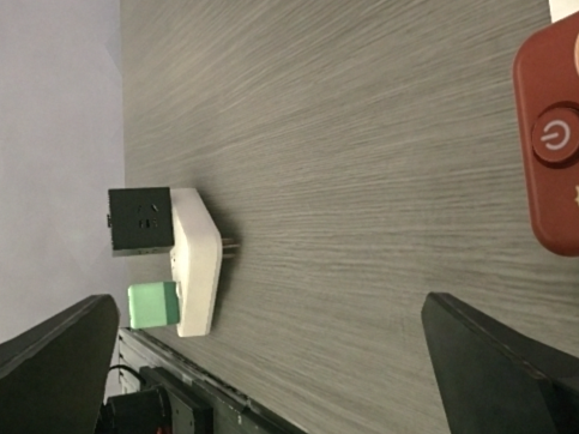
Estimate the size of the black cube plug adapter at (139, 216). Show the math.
Physical size ≈ 7.0 cm
Edges: (137, 188), (142, 255)
Size in pixels = sqrt((142 - 137)^2 + (255 - 188)^2) = 67 px
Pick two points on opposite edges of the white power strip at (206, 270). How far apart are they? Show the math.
Physical size ≈ 12.7 cm
Edges: (206, 209), (206, 334)
Size in pixels = 334 - 209 = 125 px
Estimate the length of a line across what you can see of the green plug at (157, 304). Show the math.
Physical size ≈ 4.5 cm
Edges: (129, 307), (178, 302)
Size in pixels = sqrt((178 - 129)^2 + (307 - 302)^2) = 49 px
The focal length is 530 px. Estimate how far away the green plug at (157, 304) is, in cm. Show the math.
Depth = focal length * physical size / size in pixels = 530 * 4.5 / 49 = 48.7 cm
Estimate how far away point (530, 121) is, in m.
0.132
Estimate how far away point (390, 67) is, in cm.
30.3
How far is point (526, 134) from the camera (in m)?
0.133
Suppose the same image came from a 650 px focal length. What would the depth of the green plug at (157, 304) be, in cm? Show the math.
Depth = focal length * physical size / size in pixels = 650 * 4.5 / 49 = 59.7 cm
